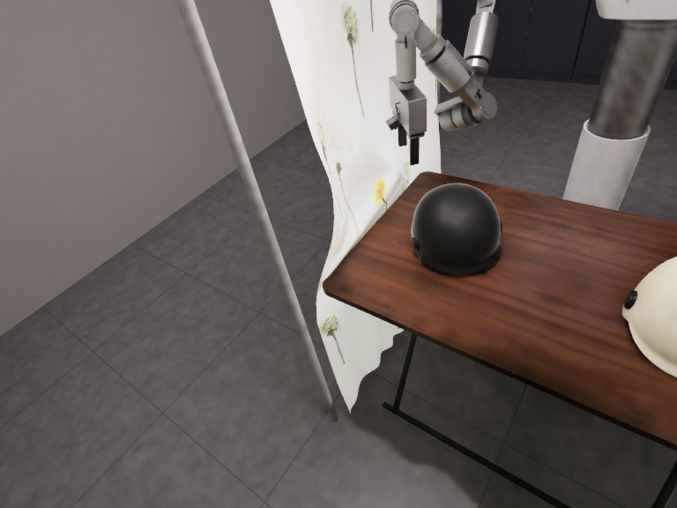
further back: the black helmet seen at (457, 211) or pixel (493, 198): pixel (493, 198)
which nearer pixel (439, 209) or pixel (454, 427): pixel (439, 209)
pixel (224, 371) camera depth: 174 centimetres
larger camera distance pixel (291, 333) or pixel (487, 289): pixel (291, 333)
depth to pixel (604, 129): 105 centimetres
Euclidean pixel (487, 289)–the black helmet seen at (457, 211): 20 centimetres
